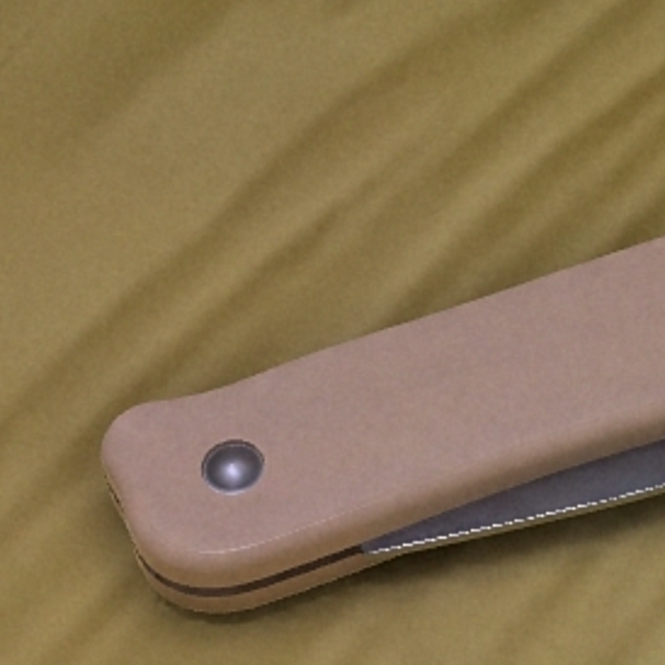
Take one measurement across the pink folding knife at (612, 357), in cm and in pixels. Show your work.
Actual size ≈ 2.5 cm
Endpoints: (583, 262), (655, 495)
Size in pixels = sqrt((655 - 583)^2 + (495 - 262)^2) = 244 px
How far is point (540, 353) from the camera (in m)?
0.283
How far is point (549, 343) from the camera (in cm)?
28.4
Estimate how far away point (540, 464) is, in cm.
27.8
